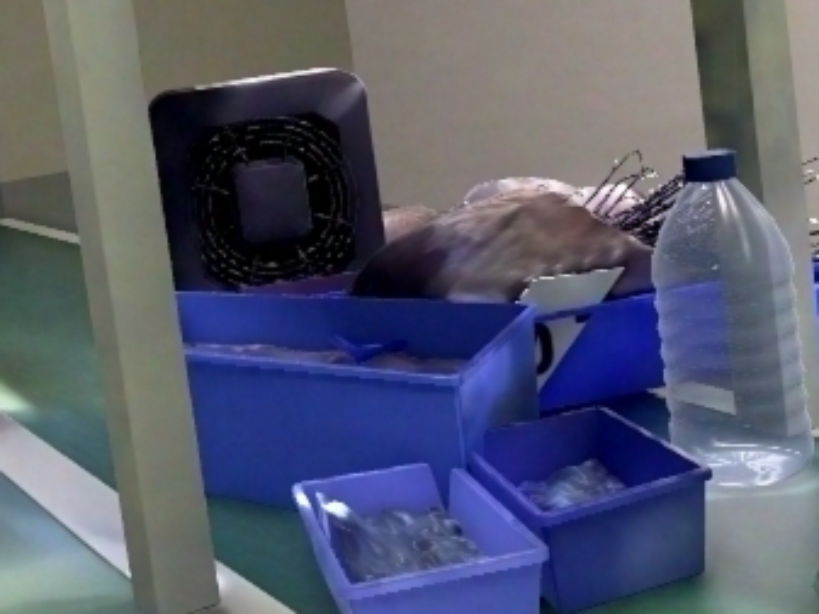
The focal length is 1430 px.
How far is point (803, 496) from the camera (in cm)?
80.4
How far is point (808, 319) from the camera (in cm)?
90.1
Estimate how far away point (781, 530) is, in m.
0.76
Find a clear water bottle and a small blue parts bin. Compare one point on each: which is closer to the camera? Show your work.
Clear water bottle: at (713, 416), depth: about 82.7 cm
Small blue parts bin: at (669, 513), depth: about 70.5 cm
Compare the depths: 70.5 < 82.7
Answer: small blue parts bin
